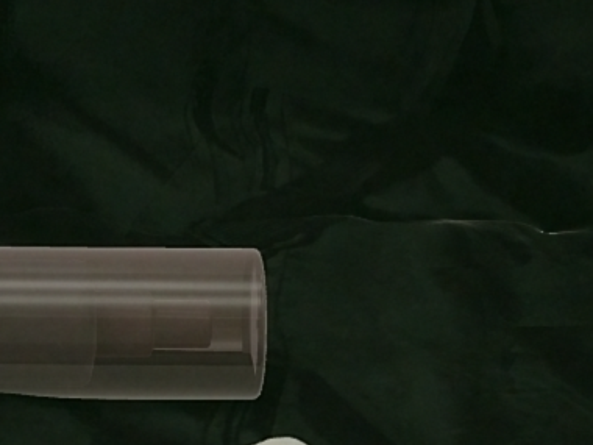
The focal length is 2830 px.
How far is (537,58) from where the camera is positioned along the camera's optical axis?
106.3cm

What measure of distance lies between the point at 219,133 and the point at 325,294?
0.092 metres

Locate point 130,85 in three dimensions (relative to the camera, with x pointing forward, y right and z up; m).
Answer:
(1.055, -0.062, 0.051)

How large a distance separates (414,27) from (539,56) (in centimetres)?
4.8

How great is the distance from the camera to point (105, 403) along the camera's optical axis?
36.37 inches

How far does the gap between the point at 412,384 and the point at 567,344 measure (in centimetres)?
6.3

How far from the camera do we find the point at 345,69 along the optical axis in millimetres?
1061

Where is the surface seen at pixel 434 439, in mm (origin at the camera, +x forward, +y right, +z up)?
(920, 45, -71)

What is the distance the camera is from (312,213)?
3.403ft

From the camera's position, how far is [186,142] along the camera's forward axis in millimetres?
1051

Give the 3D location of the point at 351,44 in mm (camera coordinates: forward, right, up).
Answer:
(1060, 21, 66)

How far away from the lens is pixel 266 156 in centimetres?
105.1

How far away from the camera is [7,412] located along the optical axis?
2.980 feet

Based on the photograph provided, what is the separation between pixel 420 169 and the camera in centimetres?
105.3

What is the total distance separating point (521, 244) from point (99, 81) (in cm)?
16.8

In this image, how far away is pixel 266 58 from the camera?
105.7cm
